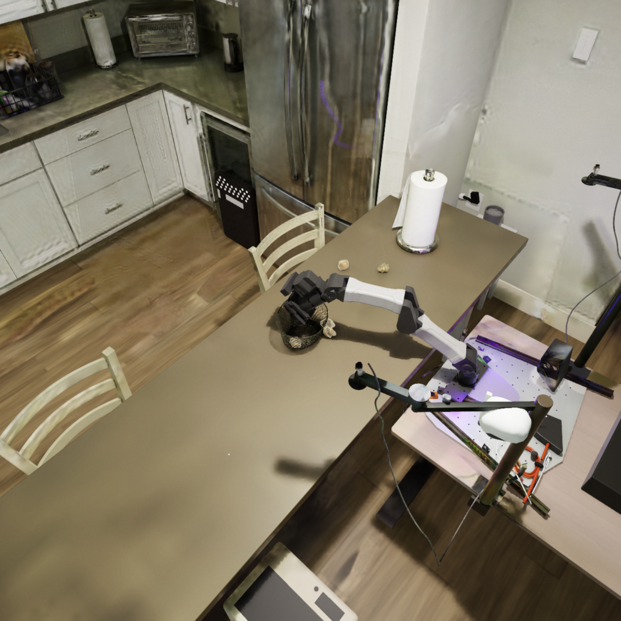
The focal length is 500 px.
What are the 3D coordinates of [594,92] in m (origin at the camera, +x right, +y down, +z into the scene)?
(1.237, -0.948, 2.176)

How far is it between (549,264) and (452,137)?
934 mm

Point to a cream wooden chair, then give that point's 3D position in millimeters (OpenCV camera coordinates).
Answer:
(275, 255), at (-156, -242, 2218)

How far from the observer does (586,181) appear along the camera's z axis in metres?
1.624

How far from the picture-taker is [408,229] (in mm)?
2038

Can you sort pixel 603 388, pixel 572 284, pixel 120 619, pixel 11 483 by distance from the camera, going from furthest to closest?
pixel 572 284 > pixel 11 483 > pixel 603 388 > pixel 120 619

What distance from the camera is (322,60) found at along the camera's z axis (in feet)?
6.931

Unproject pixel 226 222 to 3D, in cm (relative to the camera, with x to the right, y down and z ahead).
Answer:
(-58.6, -61.3, 349.6)

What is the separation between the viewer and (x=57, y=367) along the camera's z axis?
282.9cm

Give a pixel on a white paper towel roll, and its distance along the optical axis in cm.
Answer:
(422,220), 197.0 cm

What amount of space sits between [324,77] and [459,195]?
3.800ft

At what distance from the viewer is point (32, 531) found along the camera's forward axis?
132.7cm

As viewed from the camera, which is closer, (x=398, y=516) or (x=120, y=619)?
(x=120, y=619)

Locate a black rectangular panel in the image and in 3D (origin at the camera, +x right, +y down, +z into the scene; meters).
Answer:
(244, 206), at (-0.427, -0.671, 3.224)

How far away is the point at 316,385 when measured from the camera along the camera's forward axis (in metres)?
1.635

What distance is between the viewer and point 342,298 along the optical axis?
155.9 cm

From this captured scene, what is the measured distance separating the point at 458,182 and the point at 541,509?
6.254ft

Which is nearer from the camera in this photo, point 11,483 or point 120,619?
point 120,619

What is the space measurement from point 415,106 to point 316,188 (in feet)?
2.351

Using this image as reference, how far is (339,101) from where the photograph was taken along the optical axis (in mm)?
2178

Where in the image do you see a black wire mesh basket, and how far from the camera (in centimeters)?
[316, 338], 176.7 centimeters
